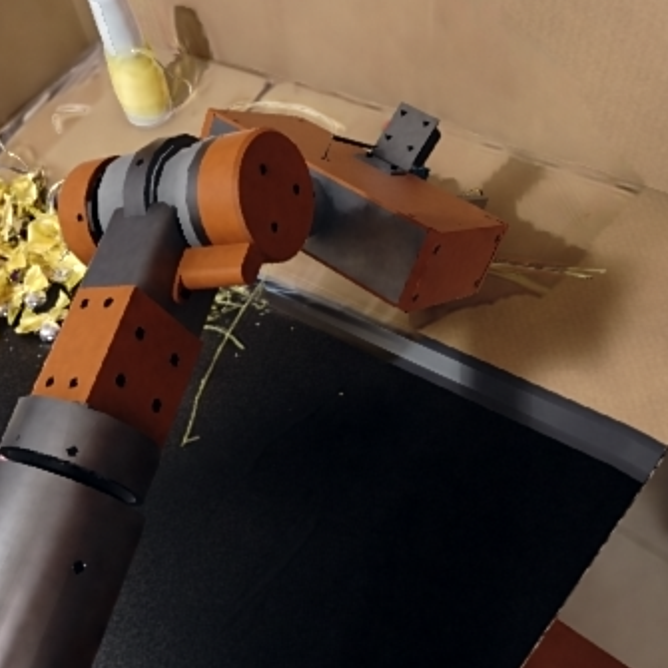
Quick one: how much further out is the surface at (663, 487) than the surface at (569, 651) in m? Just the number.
0.369
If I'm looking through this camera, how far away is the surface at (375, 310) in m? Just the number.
0.575
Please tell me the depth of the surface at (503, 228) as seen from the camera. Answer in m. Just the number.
0.469
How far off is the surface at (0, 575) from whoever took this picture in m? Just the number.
0.230
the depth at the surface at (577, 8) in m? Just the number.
0.533
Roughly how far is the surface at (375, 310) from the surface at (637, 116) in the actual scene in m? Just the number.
0.210
